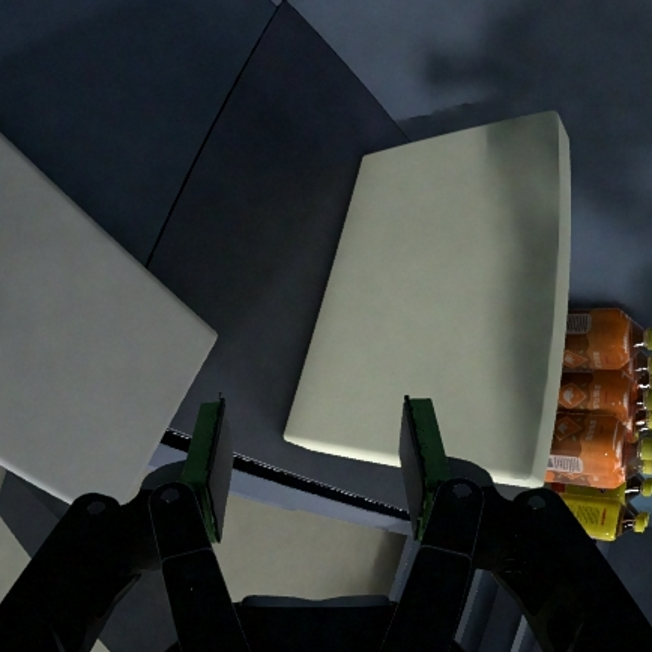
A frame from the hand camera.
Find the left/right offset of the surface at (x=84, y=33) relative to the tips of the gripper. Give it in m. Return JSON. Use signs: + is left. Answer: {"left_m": 0.137}
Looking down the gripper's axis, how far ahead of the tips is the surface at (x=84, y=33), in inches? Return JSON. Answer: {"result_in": 6.5}
